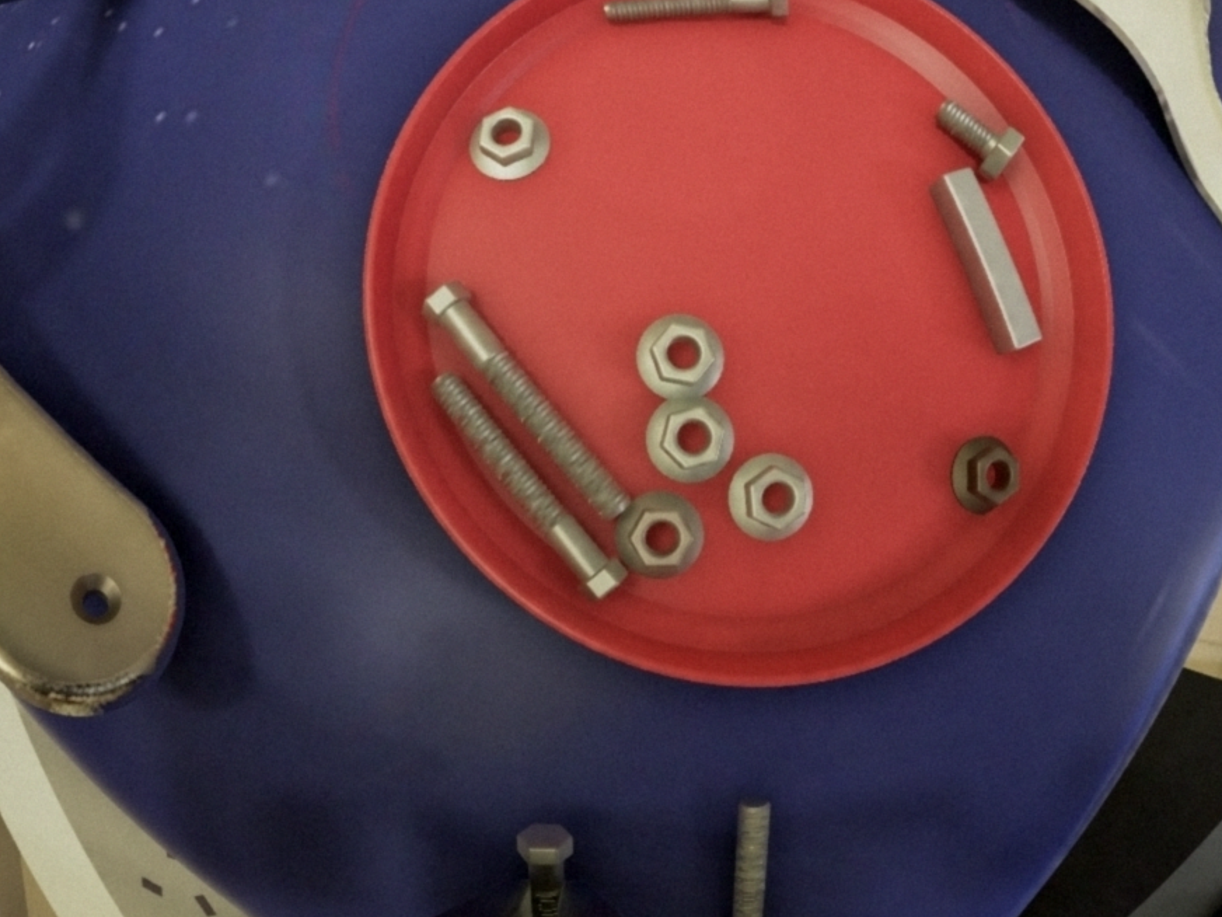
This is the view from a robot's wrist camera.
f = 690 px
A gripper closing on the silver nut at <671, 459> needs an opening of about 1.4 cm.
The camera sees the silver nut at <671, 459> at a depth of 10.5 cm.
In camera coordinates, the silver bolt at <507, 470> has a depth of 10.2 cm.
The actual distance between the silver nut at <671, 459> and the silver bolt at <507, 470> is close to 2.5 cm.
